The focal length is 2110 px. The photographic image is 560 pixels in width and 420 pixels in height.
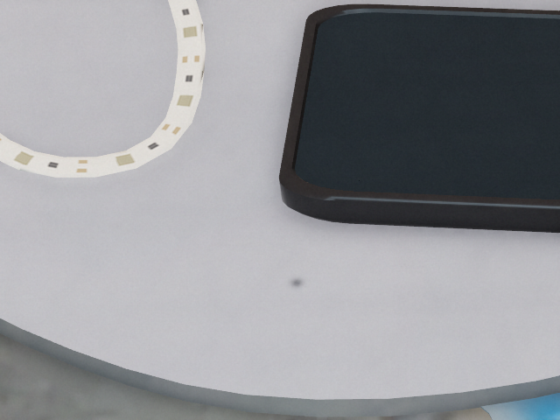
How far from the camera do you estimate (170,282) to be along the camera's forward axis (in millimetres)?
551

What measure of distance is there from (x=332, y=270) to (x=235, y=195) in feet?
0.129

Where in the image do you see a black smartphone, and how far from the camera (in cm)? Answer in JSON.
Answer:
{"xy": [449, 104], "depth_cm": 57.5}

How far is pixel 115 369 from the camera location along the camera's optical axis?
535mm

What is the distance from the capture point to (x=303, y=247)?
21.89 inches

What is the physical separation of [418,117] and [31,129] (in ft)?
0.363

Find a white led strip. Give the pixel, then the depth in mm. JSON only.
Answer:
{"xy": [190, 30], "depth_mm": 618}

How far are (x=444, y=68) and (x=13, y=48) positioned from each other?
5.11 inches

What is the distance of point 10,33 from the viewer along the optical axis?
24.69 inches

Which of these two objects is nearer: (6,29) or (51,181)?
(51,181)

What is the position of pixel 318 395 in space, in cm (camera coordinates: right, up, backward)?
(0.9, -4.6, -52.1)

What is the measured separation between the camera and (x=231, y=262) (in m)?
0.554

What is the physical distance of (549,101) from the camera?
0.572m

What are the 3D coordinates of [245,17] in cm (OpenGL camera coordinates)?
(-1.0, 5.7, -62.3)

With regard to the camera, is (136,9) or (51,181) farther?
(136,9)

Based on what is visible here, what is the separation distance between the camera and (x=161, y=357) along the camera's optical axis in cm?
53.4

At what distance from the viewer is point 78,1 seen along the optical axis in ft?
2.083

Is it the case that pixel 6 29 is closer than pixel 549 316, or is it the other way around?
pixel 549 316
